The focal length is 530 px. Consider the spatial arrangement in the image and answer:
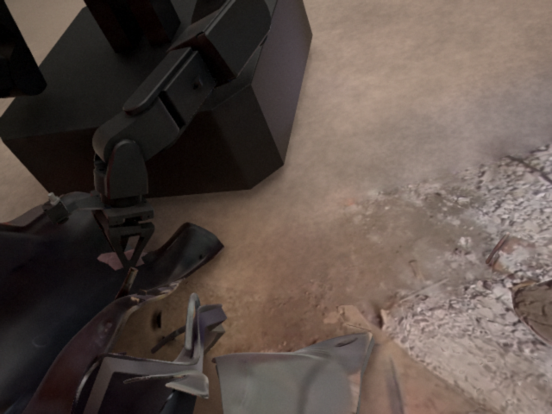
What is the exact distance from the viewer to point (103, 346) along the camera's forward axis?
0.61 meters

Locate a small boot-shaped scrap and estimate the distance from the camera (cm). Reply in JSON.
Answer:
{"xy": [112, 260], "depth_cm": 80.1}

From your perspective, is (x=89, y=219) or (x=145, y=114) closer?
(x=145, y=114)

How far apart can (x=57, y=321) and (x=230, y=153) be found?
42.3 cm

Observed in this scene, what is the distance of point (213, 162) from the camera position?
1.04m

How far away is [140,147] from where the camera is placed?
72.7cm

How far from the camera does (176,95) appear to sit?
0.75m

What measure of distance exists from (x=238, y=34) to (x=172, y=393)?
0.55 m

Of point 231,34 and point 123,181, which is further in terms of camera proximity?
point 231,34

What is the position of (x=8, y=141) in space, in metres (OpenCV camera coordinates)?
(-0.553, -0.135, 1.098)

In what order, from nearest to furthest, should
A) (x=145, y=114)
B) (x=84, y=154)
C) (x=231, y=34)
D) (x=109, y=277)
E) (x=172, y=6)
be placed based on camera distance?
(x=145, y=114) → (x=231, y=34) → (x=109, y=277) → (x=84, y=154) → (x=172, y=6)

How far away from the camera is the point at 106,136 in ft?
2.33

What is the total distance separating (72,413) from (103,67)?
0.85 m

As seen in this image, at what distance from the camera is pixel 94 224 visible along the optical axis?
3.547 ft

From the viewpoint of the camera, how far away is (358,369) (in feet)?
2.38

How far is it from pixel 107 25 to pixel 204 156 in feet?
1.29

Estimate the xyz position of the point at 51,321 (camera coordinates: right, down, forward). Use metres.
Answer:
(-0.371, 0.189, 0.879)

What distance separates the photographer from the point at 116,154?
0.70 meters
